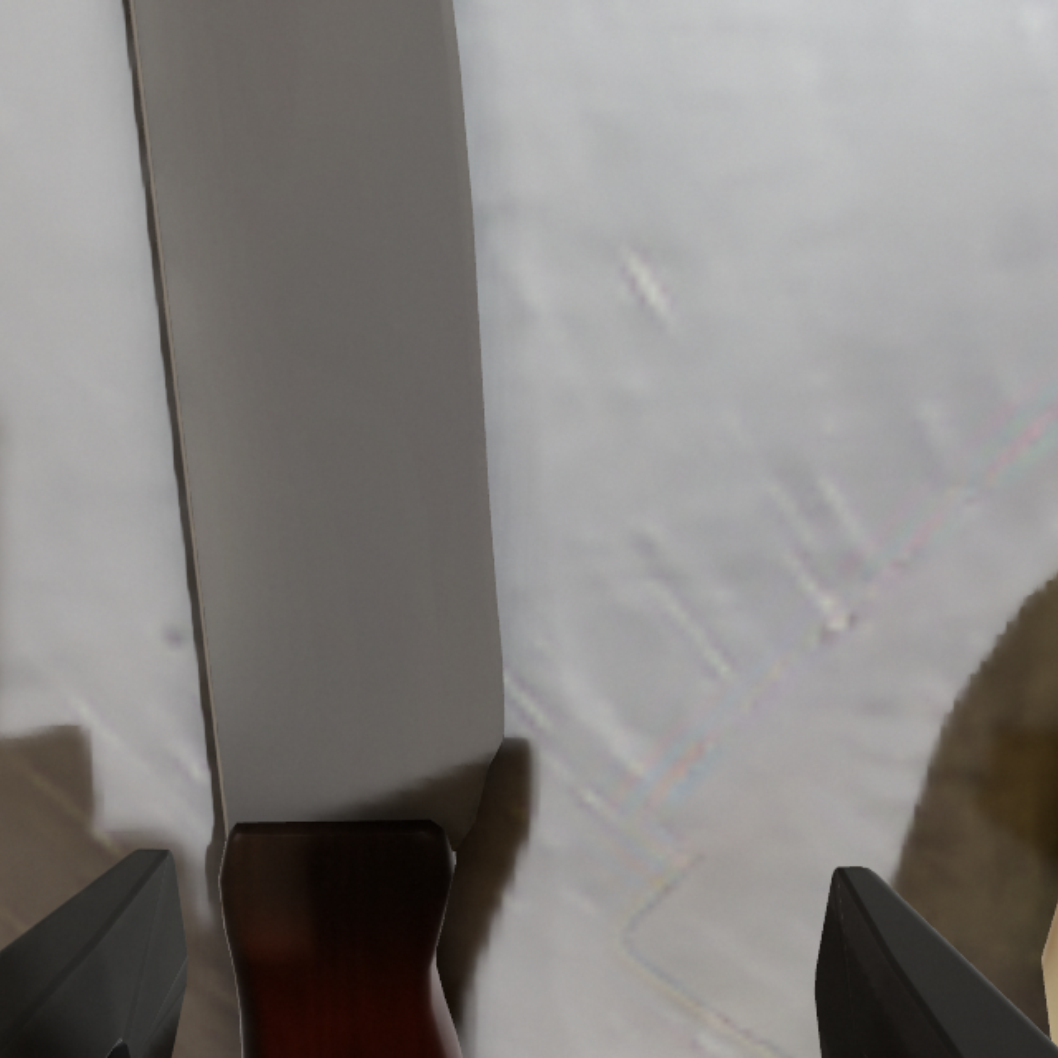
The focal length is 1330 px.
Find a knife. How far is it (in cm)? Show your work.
Pixel: (361, 610)
Edges: (192, 539), (490, 509)
Size in the image = sqrt((490 - 192)**2 + (539 - 509)**2) = 300 px
Real size ~ 3.6 cm
Depth = focal length * real size / size in the image = 1330 * 3.6 / 300 = 16.0 cm
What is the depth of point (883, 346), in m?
0.155
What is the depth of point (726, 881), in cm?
19.1
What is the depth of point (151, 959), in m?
0.102
